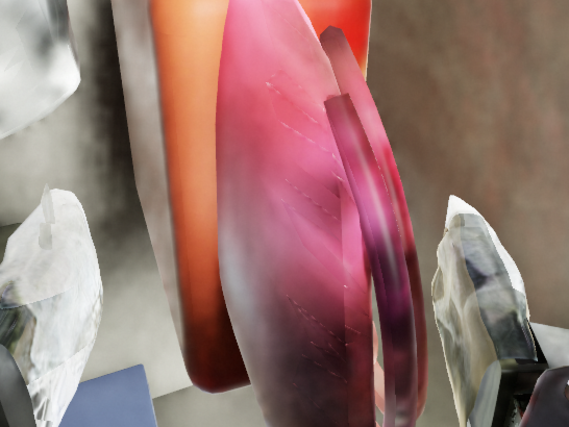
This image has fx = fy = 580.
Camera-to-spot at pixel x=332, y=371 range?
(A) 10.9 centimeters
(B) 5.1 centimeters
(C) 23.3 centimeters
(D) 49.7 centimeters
A
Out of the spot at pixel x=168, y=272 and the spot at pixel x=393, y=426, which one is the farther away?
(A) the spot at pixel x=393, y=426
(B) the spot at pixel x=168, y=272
B
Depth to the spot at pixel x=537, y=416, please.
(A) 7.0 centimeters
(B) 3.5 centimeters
A
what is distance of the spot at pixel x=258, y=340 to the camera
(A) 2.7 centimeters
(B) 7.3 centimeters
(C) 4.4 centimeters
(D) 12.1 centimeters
D
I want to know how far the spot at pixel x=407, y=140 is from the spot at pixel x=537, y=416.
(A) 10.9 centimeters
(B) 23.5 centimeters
A
